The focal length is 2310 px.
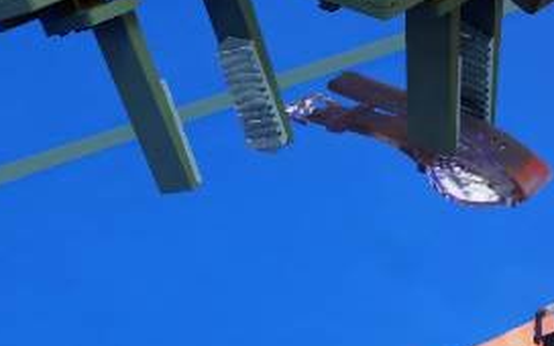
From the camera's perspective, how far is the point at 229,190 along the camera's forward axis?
110.92 inches

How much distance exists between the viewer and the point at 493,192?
995 millimetres

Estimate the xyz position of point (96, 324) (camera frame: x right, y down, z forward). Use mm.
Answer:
(-200, 168, 2559)

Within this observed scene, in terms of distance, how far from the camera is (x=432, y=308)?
259.1cm

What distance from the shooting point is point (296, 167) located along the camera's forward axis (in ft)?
9.403

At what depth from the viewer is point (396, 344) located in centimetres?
252.7

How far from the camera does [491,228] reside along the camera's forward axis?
2741 mm

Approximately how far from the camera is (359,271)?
265.7 centimetres

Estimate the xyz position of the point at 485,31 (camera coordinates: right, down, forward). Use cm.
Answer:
(9.0, -6.1, 99.7)

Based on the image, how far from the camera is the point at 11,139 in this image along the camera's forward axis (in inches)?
115.21

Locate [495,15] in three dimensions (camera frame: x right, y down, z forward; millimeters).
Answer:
(94, -68, 991)

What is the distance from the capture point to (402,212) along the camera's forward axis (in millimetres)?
2773
